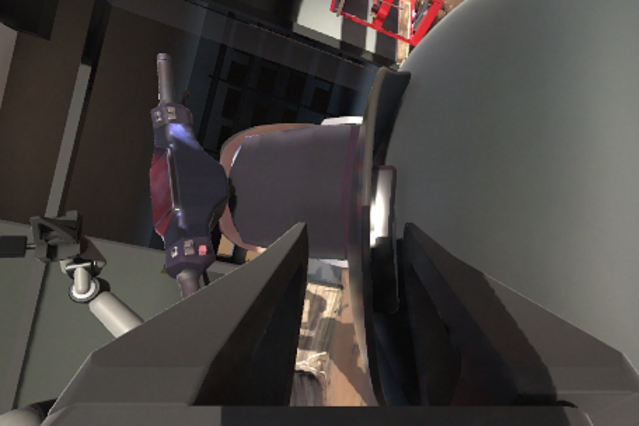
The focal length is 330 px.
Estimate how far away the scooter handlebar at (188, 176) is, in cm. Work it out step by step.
Real size ≈ 17.2 cm
Edge pixels: (149, 176), (227, 176)
Size in pixels = 227 - 149 = 78 px
Depth = focal length * real size / size in pixels = 330 * 17.2 / 78 = 72.8 cm
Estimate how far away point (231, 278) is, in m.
0.073
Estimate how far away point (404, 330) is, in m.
0.189
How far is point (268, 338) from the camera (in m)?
0.098
